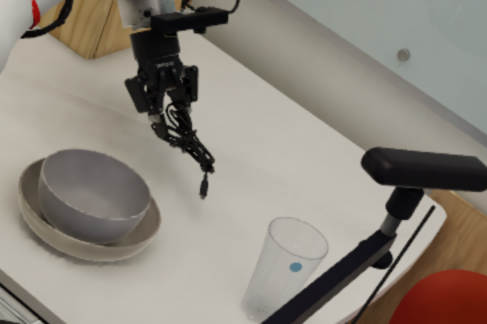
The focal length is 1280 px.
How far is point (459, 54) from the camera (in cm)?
234.0
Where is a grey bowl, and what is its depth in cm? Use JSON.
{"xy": [68, 187], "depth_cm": 195.6}
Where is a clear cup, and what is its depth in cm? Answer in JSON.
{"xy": [295, 238], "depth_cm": 190.4}
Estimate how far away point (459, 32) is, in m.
2.328
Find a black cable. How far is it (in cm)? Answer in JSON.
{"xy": [186, 142], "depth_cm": 201.8}
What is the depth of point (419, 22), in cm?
236.2
